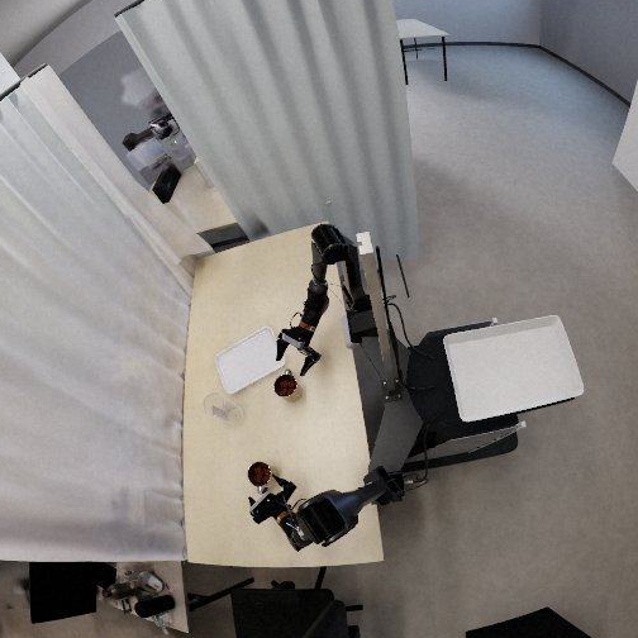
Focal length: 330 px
camera-to-pixel (261, 379) minus camera-to-clear container at (228, 410) (cm)? Answer: 16.9
Determine whether the white tray at (260, 352) is positioned at a distance of less than 300 centimetres from the camera. Return a boolean. Answer: True
Which sits closer to the camera, pixel (223, 287) or pixel (409, 381), in this frame? Answer: pixel (409, 381)
How far off is the white tray at (260, 352) from the clear container at (228, 410) (cm)? Answer: 29.0
